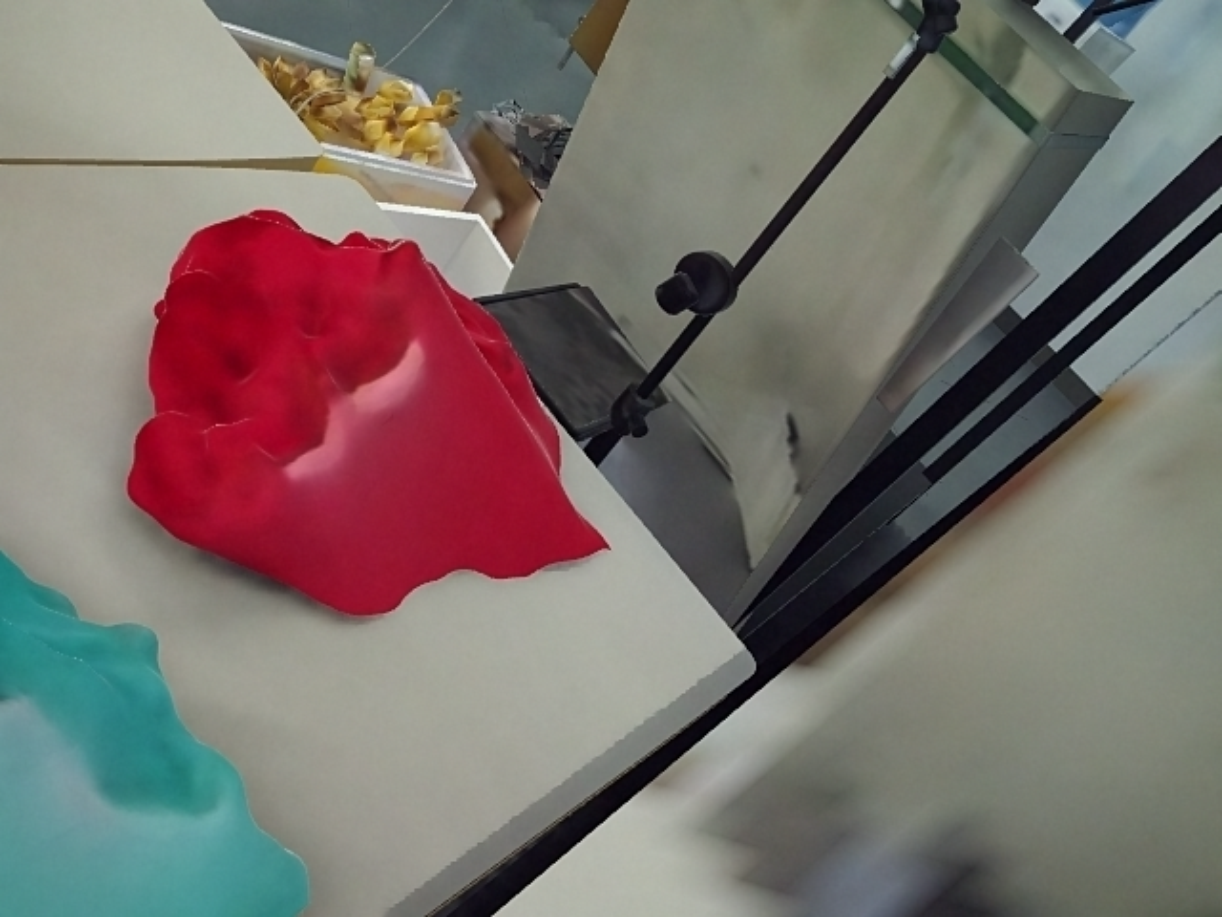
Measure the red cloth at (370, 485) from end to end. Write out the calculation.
Real size ≈ 18.5 cm
Edges: (343, 612), (421, 250)
Size in pixels = √((421 - 343)² + (612 - 250)²) = 370 px
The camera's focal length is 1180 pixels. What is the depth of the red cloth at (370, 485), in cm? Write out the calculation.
Distance from the camera = focal length · real size / size in pixels = 1180 · 18.5 / 370 = 59.0 cm
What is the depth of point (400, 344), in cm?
57.7
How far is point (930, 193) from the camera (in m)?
1.048
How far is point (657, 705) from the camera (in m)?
0.620
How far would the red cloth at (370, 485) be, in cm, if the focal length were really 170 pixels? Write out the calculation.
Distance from the camera = focal length · real size / size in pixels = 170 · 18.5 / 370 = 8.5 cm
